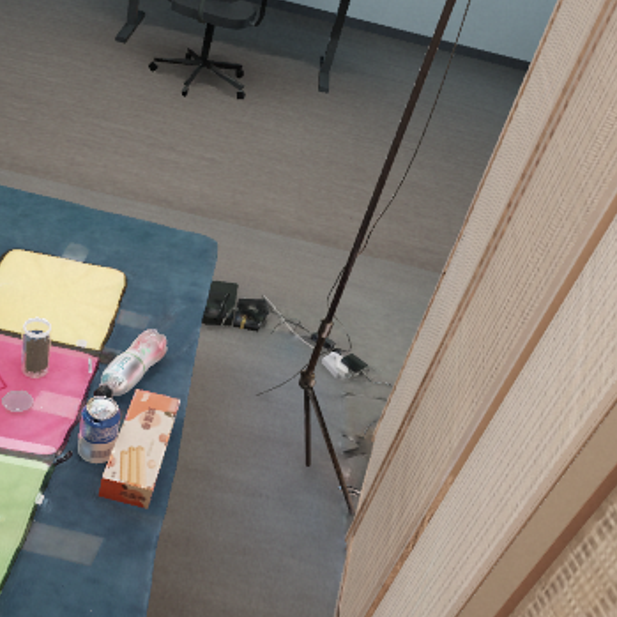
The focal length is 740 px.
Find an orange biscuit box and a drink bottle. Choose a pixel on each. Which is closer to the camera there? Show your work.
Orange biscuit box: at (135, 455), depth: about 125.1 cm
Drink bottle: at (115, 375), depth: about 138.1 cm
Compare the depths: 125.1 < 138.1
Closer: orange biscuit box
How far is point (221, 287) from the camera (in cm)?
294.7
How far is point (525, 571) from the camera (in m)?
0.65
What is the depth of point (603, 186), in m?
1.01
